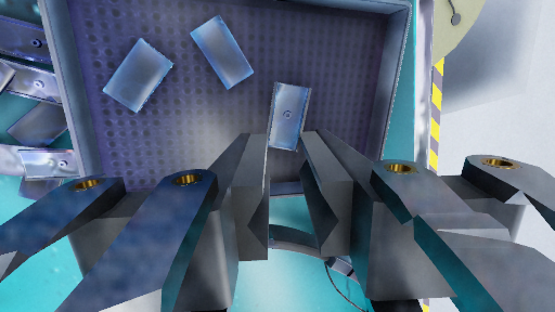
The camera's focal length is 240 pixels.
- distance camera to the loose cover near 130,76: 10.2 cm.
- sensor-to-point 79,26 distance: 9.5 cm.
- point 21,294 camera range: 14.2 cm.
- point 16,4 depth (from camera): 10.2 cm.
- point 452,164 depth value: 126.1 cm.
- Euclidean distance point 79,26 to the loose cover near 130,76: 2.4 cm.
